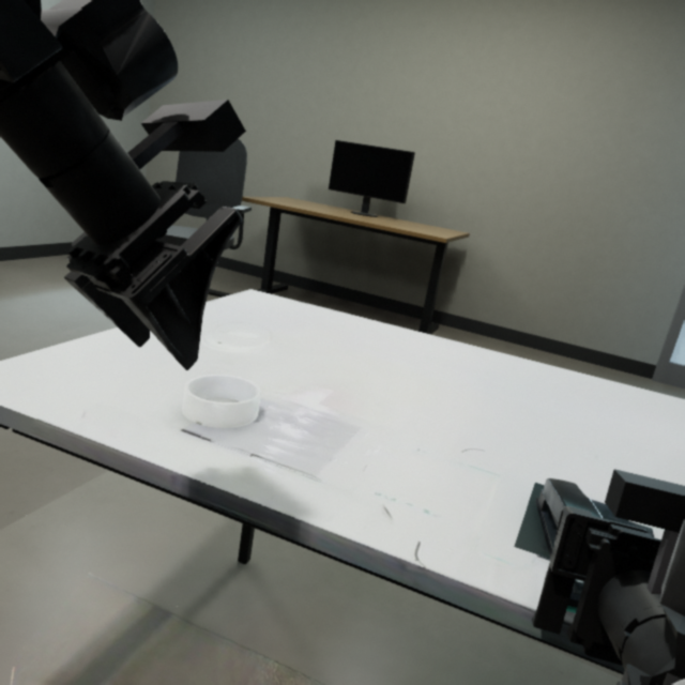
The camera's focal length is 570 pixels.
Along the camera's viewing axis, pixel (189,487) is 23.5 inches out.
Relative to the camera, the white tape roll at (203,417) sits at a depth of 27.6 inches.
Pixel (62,543) sits 59.7 inches from the camera.
From the viewpoint of this photo, pixel (198,522) is 66.4 inches away.
The vector from the white tape roll at (203,417) to pixel (198,522) has a length of 43.7 inches.
The range from the camera to pixel (173,204) is 15.6 inches.
Taking depth into account, pixel (189,487) and pixel (134,162) are 13.5 inches apart.
